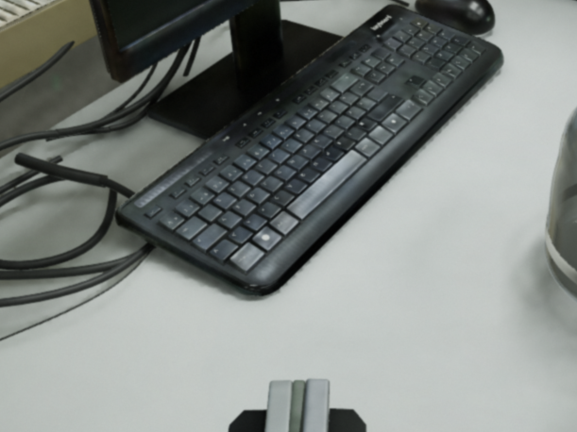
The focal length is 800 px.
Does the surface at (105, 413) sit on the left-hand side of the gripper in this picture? Yes
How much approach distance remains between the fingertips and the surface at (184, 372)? 34.9 centimetres in the pointing direction.
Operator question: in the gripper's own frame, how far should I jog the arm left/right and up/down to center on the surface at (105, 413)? Go 15.1 centimetres to the left and 26.8 centimetres down.
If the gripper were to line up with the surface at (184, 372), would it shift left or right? For the surface at (184, 372), it's left.
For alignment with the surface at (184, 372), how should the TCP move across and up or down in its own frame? In gripper coordinates, pointing the fingers straight at the surface at (184, 372) calls for a shift of 10.1 centimetres to the left and 25.8 centimetres down.
